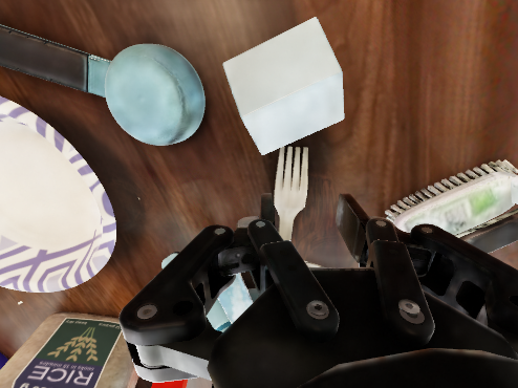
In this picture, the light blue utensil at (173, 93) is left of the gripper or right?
left

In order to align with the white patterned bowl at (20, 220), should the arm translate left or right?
Left.

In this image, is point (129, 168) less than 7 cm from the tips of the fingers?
no

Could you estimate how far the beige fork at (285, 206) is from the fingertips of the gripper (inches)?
That's about 1.9 in.

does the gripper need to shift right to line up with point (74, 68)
no

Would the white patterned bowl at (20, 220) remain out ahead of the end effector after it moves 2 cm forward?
yes

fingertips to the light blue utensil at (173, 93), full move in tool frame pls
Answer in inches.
It's 3.1 in to the left, 2.5 in up and 0.9 in forward.

